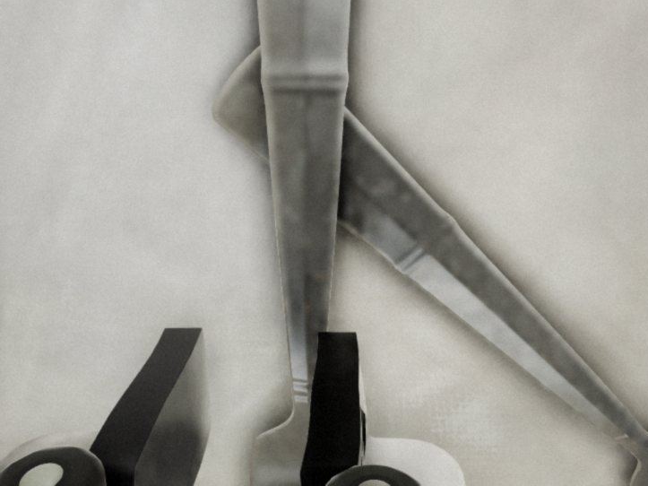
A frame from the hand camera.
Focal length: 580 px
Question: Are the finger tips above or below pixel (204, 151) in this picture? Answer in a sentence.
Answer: In the picture, the finger tips are below pixel (204, 151).

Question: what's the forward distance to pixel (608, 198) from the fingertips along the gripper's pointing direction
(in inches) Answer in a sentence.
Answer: Along the gripper's pointing direction, pixel (608, 198) lies ahead of the fingertips by 1.2 inches.

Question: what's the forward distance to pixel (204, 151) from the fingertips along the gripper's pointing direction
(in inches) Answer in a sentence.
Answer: Along the gripper's pointing direction, pixel (204, 151) lies ahead of the fingertips by 1.1 inches.

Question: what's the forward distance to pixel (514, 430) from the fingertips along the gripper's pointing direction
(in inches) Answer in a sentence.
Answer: Along the gripper's pointing direction, pixel (514, 430) lies ahead of the fingertips by 1.2 inches.

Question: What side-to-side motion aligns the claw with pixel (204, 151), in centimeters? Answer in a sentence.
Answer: The left/right displacement of pixel (204, 151) relative to the tool tip is 1.5 centimeters left.

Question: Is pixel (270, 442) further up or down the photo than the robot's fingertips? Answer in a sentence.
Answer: Pixel (270, 442) is further down in the photo.

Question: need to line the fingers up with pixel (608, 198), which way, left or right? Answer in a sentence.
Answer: To line up with pixel (608, 198), the gripper must shift right.

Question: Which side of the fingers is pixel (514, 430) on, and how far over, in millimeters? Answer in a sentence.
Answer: The sideways correction needed to align the end effector with pixel (514, 430) is 56 millimeters right.

